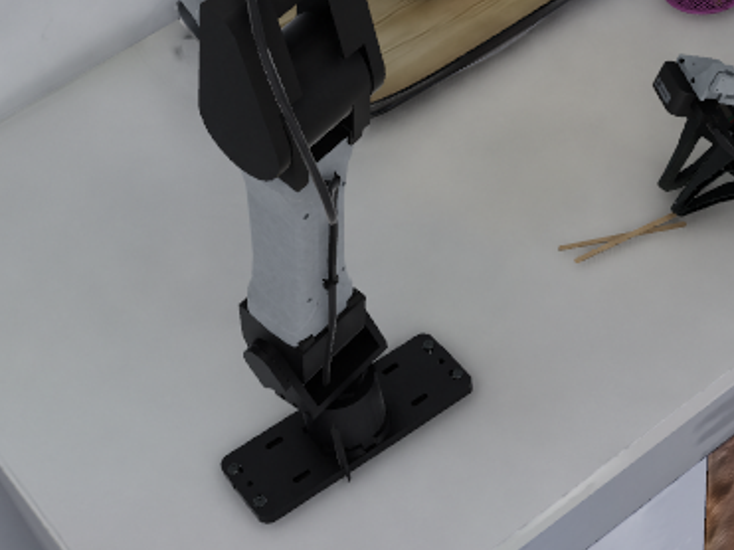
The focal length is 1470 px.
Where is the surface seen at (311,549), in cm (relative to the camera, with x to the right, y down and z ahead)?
(-4.1, 20.2, 108.2)

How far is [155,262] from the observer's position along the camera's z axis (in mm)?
1302

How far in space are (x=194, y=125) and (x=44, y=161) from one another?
146 mm

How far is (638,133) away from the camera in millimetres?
1315

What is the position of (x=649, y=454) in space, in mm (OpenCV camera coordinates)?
(218, 138, 1127)

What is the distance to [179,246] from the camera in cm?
131.0

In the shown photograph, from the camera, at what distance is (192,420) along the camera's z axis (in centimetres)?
117.9

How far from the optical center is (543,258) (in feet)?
4.051

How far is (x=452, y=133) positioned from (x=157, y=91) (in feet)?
1.000

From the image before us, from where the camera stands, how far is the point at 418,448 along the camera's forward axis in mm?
1127

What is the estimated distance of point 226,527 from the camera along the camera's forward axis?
3.630 ft

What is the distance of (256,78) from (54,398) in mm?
519

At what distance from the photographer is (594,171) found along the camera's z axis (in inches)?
50.88

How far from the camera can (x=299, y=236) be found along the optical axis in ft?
3.026

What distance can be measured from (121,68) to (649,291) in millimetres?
600

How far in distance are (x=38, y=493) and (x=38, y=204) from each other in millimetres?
325

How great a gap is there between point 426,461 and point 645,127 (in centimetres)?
39.7

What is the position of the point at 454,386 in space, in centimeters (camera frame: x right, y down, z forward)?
(6.8, 8.7, 114.7)
